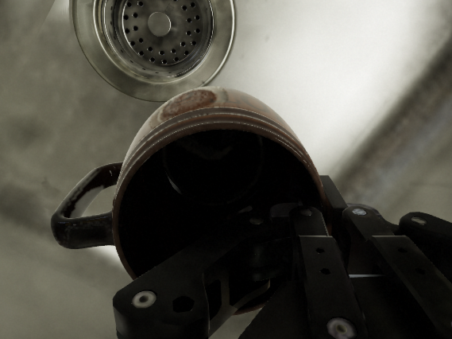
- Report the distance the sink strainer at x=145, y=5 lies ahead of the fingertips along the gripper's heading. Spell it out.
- fifteen centimetres
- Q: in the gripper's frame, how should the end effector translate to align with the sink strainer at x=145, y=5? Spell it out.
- eleven centimetres left, then nine centimetres up
